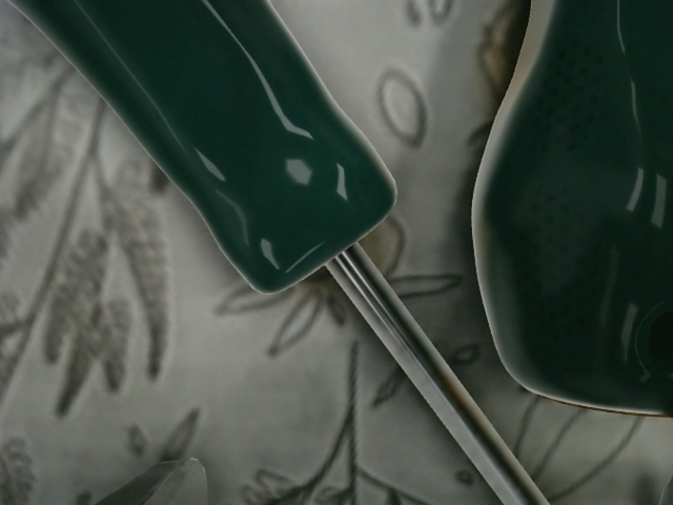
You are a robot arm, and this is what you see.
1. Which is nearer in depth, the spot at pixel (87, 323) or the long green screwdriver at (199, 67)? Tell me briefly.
Should be the long green screwdriver at (199, 67).
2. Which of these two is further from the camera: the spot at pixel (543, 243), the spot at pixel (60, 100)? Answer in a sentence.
That would be the spot at pixel (60, 100).
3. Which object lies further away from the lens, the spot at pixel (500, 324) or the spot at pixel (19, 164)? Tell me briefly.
the spot at pixel (19, 164)
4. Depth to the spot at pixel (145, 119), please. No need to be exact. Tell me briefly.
Estimated at 9 centimetres.
